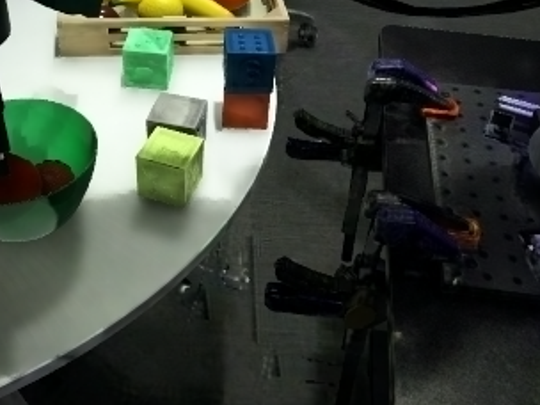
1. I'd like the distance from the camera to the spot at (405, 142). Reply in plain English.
It's about 73.8 centimetres away.
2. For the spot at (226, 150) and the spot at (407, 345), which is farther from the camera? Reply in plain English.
I think the spot at (226, 150).
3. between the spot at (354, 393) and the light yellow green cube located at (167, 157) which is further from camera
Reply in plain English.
Farther: the spot at (354, 393)
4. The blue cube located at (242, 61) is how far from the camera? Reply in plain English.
Maybe 74.0 centimetres.
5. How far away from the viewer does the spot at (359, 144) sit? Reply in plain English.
The depth is 79.2 centimetres.
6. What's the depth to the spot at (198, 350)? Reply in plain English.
Roughly 145.0 centimetres.
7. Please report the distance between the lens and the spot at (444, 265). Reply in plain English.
The spot at (444, 265) sits about 60.2 centimetres away.
